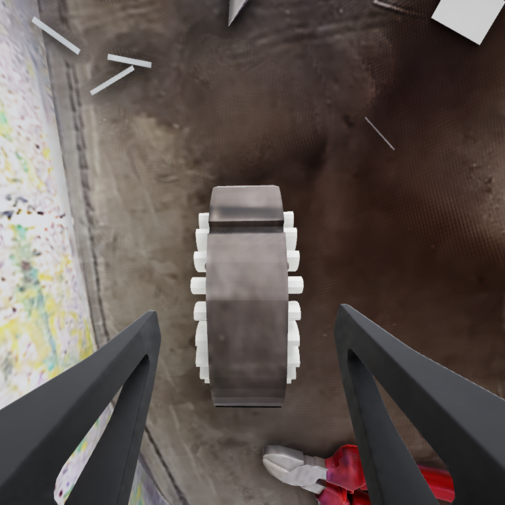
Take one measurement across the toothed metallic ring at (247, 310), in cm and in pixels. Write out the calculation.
Real size ~ 8.4 cm
Edges: (247, 185), (247, 407)
Size in pixels = 407 - 185 = 222 px
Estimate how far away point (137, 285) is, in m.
0.208
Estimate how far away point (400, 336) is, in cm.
20.9
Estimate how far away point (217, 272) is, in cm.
10.4
